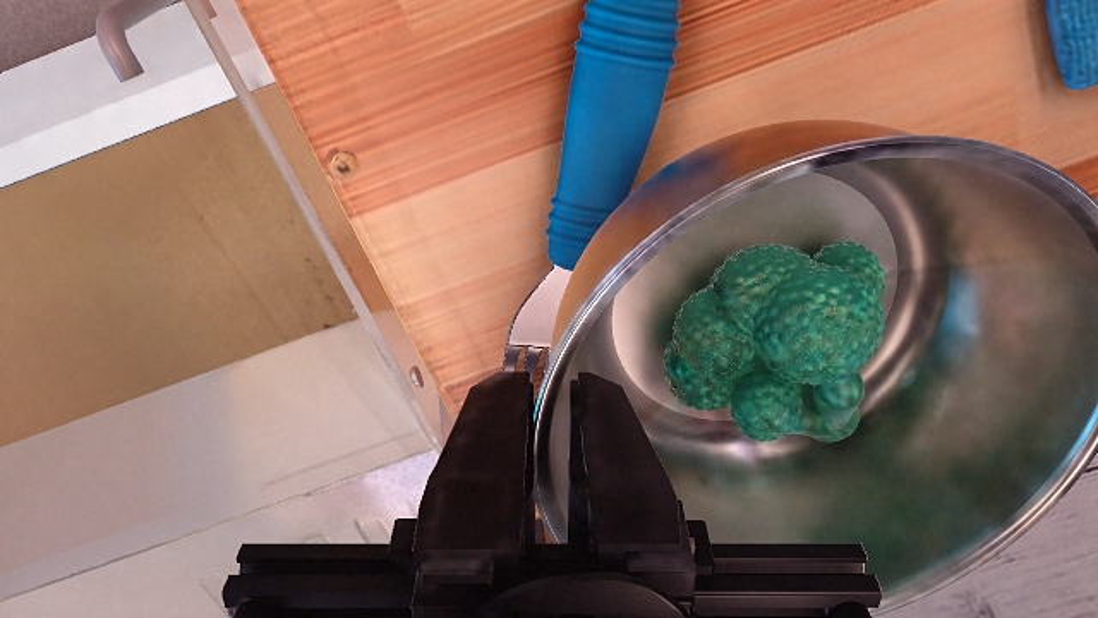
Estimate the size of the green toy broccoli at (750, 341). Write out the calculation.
Actual size: about 4.3 cm
Opposite edges: (672, 341), (881, 341)
Size in the image = 881 - 672 = 209 px
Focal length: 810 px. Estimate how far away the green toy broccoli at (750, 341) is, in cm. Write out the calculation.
Distance = focal length * actual size / size in the image = 810 * 4.3 / 209 = 16.7 cm
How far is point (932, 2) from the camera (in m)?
0.207
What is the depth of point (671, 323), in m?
0.199
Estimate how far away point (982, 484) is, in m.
0.188
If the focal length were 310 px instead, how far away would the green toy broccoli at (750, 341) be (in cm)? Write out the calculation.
Distance = focal length * actual size / size in the image = 310 * 4.3 / 209 = 6.4 cm
